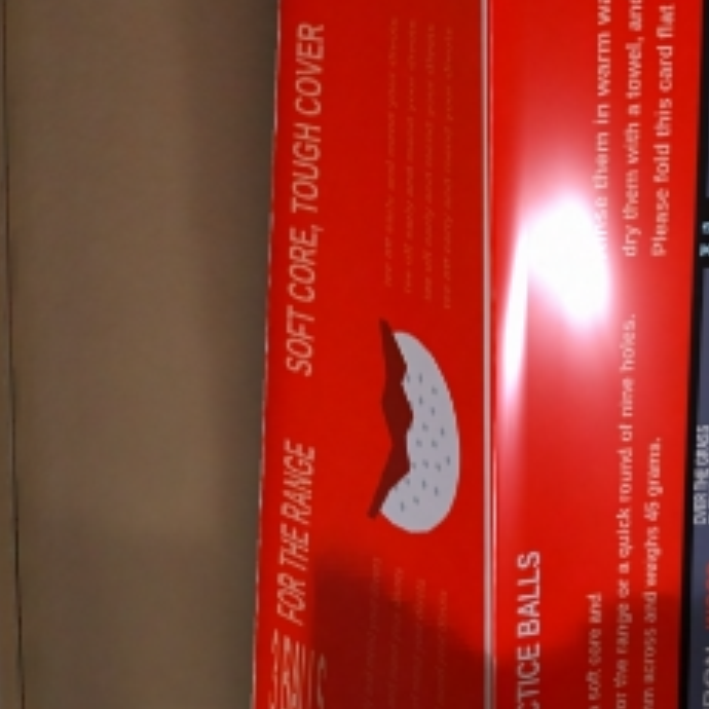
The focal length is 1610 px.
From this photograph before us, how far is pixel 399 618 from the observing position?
6.66 inches

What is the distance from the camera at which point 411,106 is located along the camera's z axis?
163mm

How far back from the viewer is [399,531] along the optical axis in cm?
16.9

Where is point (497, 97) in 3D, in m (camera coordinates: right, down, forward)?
(0.013, -0.023, 0.147)

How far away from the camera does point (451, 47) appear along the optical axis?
15.4 centimetres

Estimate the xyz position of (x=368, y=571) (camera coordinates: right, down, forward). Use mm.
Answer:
(1, 24, 174)

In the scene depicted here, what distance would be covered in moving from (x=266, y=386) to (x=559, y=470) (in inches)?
1.82

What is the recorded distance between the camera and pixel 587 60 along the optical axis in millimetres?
148

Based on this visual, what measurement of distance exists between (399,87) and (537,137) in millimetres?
22

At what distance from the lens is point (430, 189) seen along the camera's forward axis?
0.525 ft

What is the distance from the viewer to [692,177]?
152 millimetres

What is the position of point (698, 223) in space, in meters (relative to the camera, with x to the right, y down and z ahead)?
(0.033, -0.012, 0.153)

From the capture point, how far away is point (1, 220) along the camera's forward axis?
0.635ft

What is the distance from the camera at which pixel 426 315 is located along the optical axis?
0.162 metres
